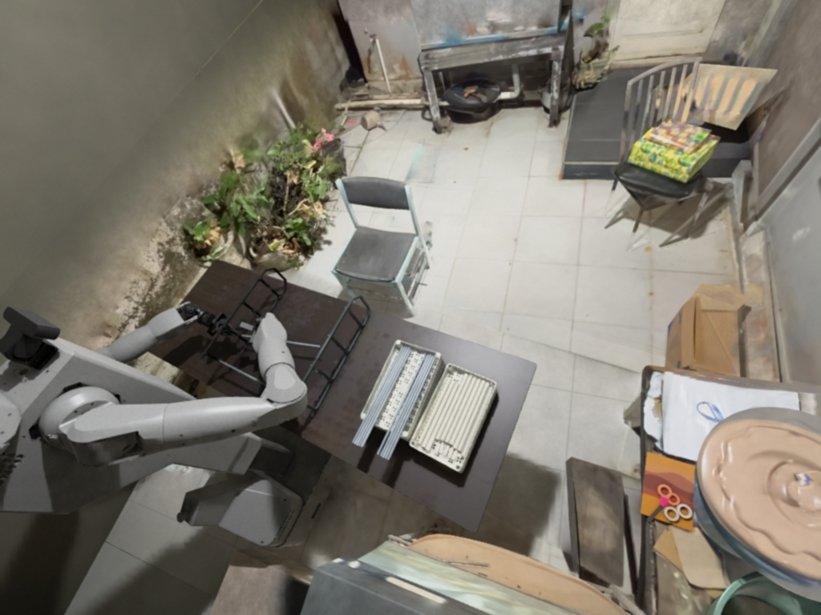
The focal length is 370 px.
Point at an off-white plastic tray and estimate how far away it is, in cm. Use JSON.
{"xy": [425, 417], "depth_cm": 127.2}
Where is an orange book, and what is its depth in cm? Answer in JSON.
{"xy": [663, 470], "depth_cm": 130.1}
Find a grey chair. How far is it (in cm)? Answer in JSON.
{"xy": [383, 254], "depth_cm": 221.0}
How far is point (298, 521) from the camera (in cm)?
173.3
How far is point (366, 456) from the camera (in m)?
1.297
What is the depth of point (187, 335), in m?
1.803
